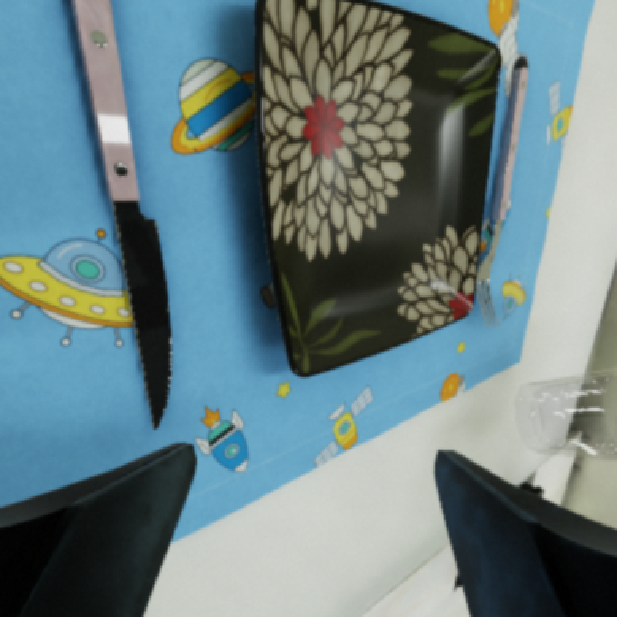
would 4.6 inches of forward travel leave the gripper short of the dark floral plate at (344,172)
Reply YES or NO. Answer: YES
Suppose you drive the end effector forward by 7.1 inches. Would you still come up short of the knife at (146,295)? Reply YES or NO. Answer: NO
how far till the fingertips are even with the clear drinking cup at (565,414)
(in inches) A rough figure will do. Answer: around 5 inches
Lateral offset direction of the knife at (146,295) relative to the TCP: left or right? Answer: left
Should you shift left or right to be lined up with the clear drinking cup at (565,414)? Answer: right
is the spot at (68,232) on the gripper's right side
Reply YES or NO. Answer: NO
